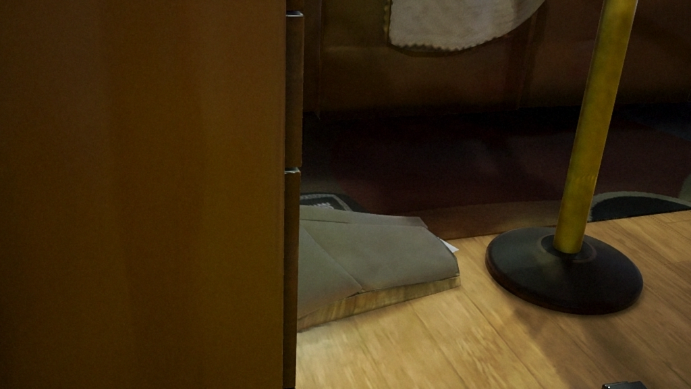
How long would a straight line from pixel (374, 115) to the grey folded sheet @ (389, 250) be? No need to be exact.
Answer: 2 ft.
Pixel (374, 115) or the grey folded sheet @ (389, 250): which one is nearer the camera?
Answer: The grey folded sheet @ (389, 250).
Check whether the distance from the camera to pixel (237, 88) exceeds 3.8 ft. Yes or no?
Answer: No.
